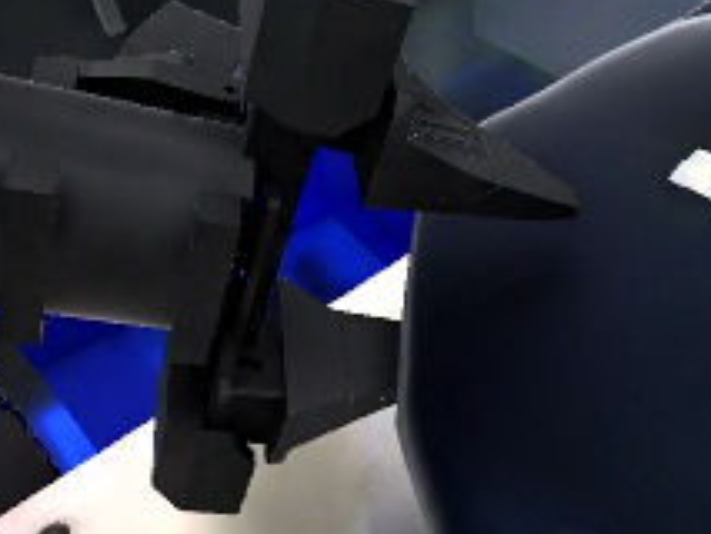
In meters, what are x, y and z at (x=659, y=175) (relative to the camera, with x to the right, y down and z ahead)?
(0.100, -0.030, 0.300)

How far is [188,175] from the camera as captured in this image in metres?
0.234

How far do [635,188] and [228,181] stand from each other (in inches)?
5.33

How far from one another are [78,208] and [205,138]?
0.036m

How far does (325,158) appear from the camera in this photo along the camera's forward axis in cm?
110.6

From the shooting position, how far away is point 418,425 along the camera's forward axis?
25.5cm

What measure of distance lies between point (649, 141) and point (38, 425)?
1.554 ft

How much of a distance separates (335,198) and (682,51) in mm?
792

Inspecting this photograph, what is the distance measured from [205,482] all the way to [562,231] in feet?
0.441

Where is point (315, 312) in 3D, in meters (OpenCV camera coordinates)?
(-0.012, 0.015, 0.303)

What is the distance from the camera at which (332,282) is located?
1.099m

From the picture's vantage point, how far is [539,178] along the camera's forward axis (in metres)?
0.259

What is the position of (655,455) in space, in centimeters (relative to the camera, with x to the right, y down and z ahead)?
(7.5, 4.7, 22.1)

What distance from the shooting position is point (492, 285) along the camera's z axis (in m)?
0.283

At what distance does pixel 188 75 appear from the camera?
0.262 meters

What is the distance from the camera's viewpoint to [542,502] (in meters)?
0.221

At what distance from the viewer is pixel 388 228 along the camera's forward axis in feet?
3.392
